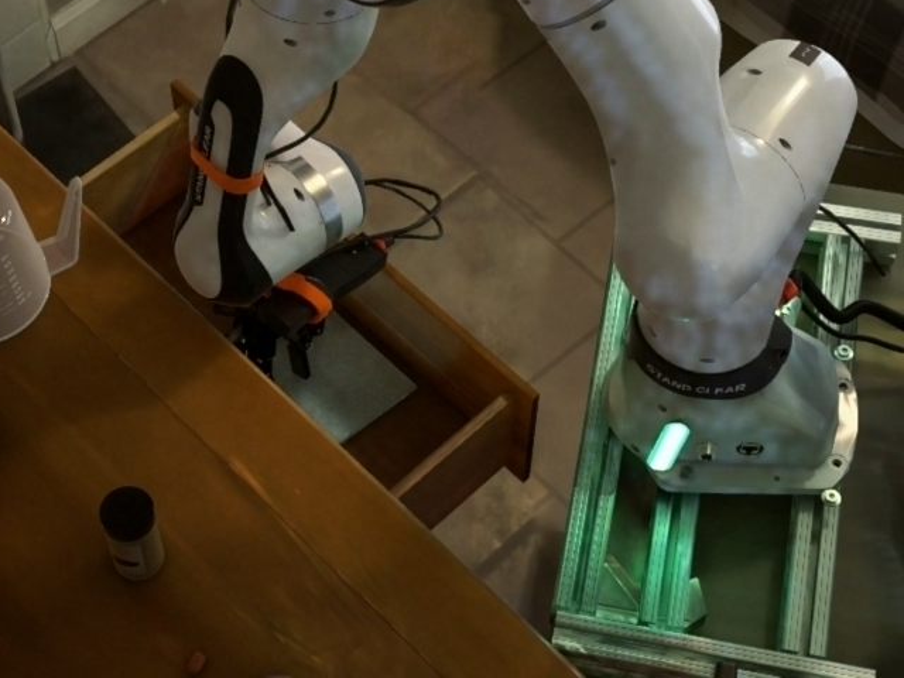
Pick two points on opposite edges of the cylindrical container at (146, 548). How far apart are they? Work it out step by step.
Physical span ≈ 4.1 cm
Edges: (113, 560), (162, 546)
Span in the image = √((162 - 113)² + (560 - 546)²) = 51 px
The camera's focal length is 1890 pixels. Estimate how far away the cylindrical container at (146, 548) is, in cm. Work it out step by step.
Distance from the camera = focal length × physical span / span in the image = 1890 × 4.1 / 51 = 151.9 cm
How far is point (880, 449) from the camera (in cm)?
172.4
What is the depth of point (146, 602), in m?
1.544
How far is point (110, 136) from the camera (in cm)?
291.0
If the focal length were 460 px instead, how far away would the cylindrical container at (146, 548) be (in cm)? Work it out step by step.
Distance from the camera = focal length × physical span / span in the image = 460 × 4.1 / 51 = 37.0 cm
